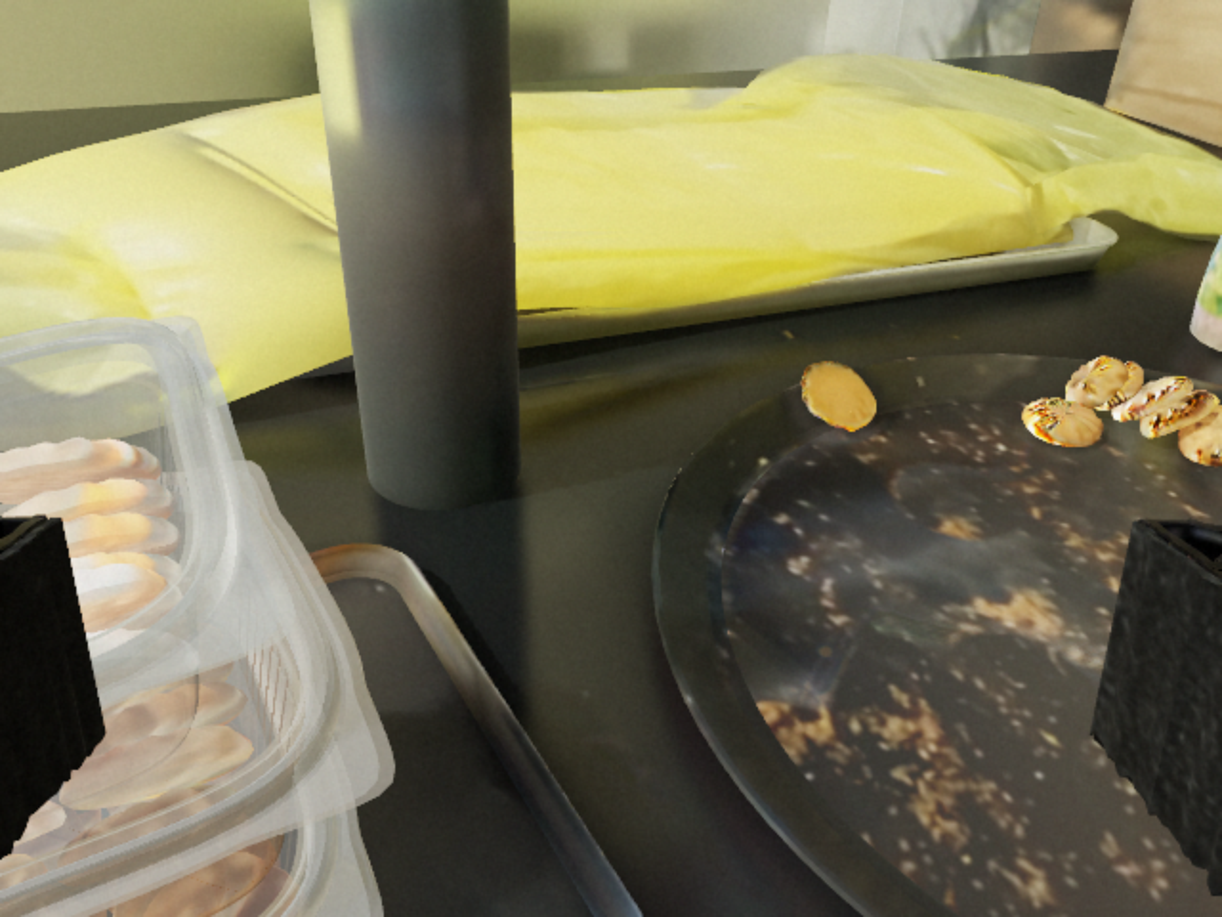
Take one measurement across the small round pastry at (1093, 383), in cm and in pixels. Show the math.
Real span ≈ 2.9 cm
Edges: (1077, 400), (1118, 359)
Span in pixels = √((1118 - 1077)² + (400 - 359)²) = 58 px
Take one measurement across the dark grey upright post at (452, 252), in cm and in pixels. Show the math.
Real span ≈ 7.0 cm
Edges: (340, 256), (515, 251)
Span in pixels = √((515 - 340)² + (256 - 251)²) = 175 px
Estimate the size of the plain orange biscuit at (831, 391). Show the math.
Real span ≈ 4.1 cm
Edges: (804, 376), (874, 415)
Span in pixels = √((874 - 804)² + (415 - 376)²) = 80 px
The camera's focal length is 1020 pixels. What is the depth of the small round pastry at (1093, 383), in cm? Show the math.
Distance from the camera = focal length · real span / span in pixels = 1020 · 2.9 / 58 = 51.0 cm
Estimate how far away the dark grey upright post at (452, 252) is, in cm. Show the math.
Distance from the camera = focal length · real span / span in pixels = 1020 · 7.0 / 175 = 40.8 cm
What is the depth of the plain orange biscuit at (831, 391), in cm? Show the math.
Distance from the camera = focal length · real span / span in pixels = 1020 · 4.1 / 80 = 52.3 cm
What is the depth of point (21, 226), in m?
0.658
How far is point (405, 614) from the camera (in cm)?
39.4
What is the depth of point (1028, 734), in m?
0.351
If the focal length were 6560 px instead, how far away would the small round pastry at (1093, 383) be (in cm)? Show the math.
Distance from the camera = focal length · real span / span in pixels = 6560 · 2.9 / 58 = 328.0 cm
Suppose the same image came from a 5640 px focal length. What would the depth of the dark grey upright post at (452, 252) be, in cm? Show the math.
Distance from the camera = focal length · real span / span in pixels = 5640 · 7.0 / 175 = 225.6 cm
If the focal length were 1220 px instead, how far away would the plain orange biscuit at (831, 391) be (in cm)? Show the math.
Distance from the camera = focal length · real span / span in pixels = 1220 · 4.1 / 80 = 62.5 cm
